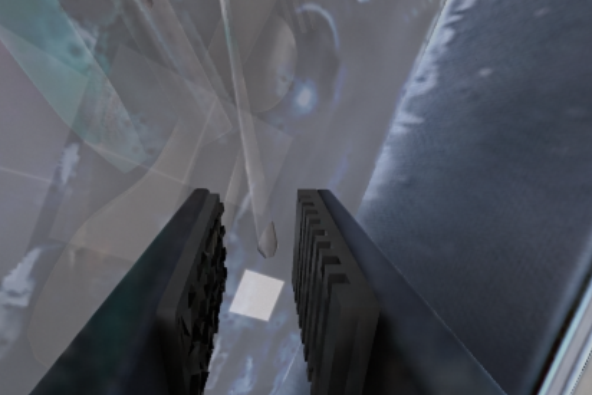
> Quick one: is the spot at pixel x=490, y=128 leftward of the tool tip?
no
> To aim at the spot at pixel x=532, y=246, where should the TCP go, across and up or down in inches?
2.9 to the right and 0.3 down
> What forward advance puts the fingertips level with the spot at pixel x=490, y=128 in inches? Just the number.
1.8
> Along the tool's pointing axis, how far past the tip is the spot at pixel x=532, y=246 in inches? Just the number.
0.4
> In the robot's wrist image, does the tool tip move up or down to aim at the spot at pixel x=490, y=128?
up
